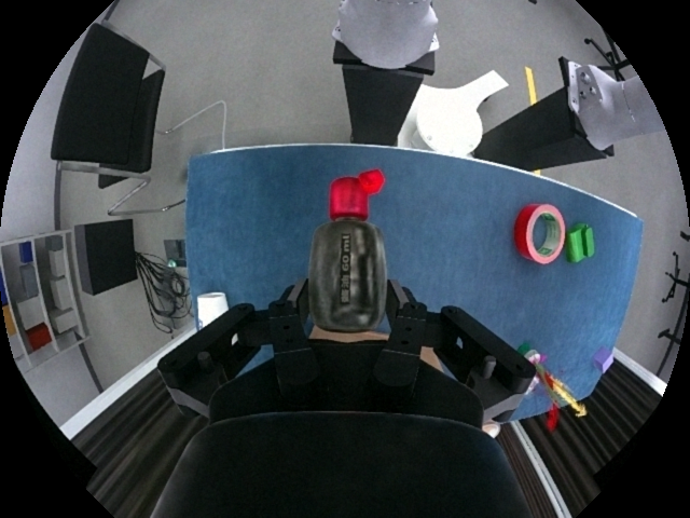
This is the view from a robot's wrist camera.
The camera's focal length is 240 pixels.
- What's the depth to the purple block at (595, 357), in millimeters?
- It's about 363 millimeters away.
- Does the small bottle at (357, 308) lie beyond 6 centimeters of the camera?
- yep
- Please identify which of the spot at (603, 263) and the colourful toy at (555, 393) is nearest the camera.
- That would be the colourful toy at (555, 393).
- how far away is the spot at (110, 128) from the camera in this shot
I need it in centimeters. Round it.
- I'd estimate 39 centimeters.
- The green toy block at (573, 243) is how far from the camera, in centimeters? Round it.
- I'd say 31 centimeters.
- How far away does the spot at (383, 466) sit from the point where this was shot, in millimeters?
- Estimated at 19 millimeters.
